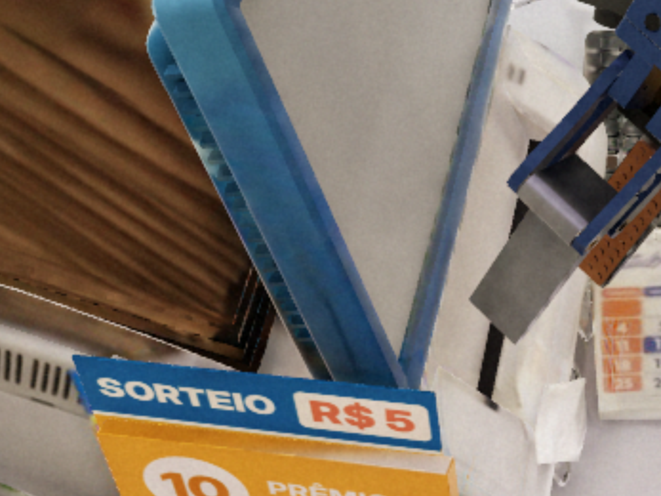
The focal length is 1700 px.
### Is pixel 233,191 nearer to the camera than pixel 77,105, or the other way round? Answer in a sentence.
Pixel 233,191 is closer to the camera.

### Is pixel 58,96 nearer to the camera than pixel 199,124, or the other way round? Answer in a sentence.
Pixel 199,124 is closer to the camera.

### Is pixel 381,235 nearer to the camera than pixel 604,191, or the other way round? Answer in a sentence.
Pixel 604,191 is closer to the camera.

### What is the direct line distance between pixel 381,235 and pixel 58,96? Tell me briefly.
Looks like 21.6 centimetres.

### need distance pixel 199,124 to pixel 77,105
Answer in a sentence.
That's roughly 21.5 centimetres.

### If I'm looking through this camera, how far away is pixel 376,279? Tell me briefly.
Estimated at 83.4 centimetres.

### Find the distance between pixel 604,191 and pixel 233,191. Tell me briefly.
Around 28.7 centimetres.

